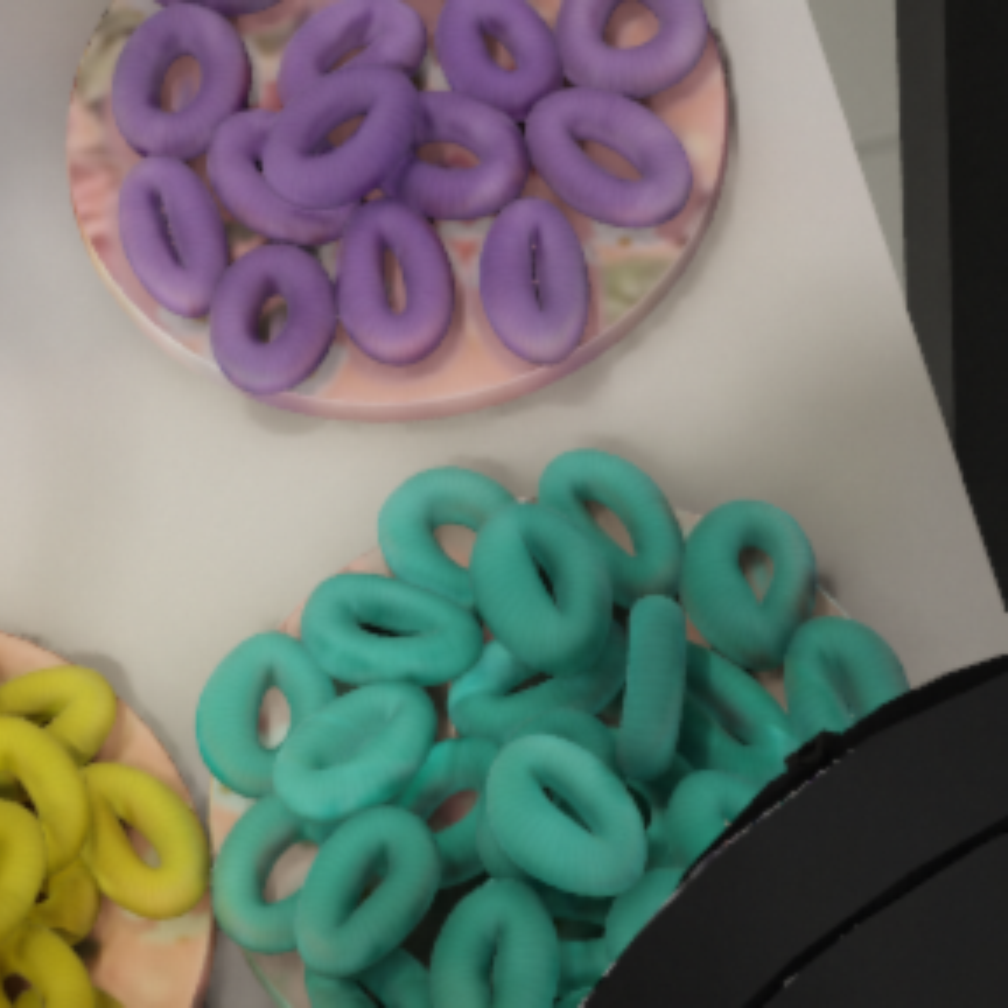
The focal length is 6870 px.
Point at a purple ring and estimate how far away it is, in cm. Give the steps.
Location: (386, 113)
Edges: (280, 197), (404, 73)
Span in the image = √((404 - 280)² + (197 - 73)²) = 175 px
Real span ≈ 2.7 cm
Depth = focal length × real span / span in the image = 6870 × 2.7 / 175 = 106.0 cm
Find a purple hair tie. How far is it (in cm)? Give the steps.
Location: (624, 208)
Edges: (528, 118), (689, 198)
Span in the image = √((689 - 528)² + (198 - 118)²) = 180 px
Real span ≈ 2.8 cm
Depth = focal length × real span / span in the image = 6870 × 2.8 / 180 = 106.9 cm
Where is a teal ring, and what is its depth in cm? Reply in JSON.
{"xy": [348, 747], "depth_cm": 97.8}
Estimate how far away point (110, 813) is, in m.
0.980
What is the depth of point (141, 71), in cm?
104.6
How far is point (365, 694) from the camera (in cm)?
98.2
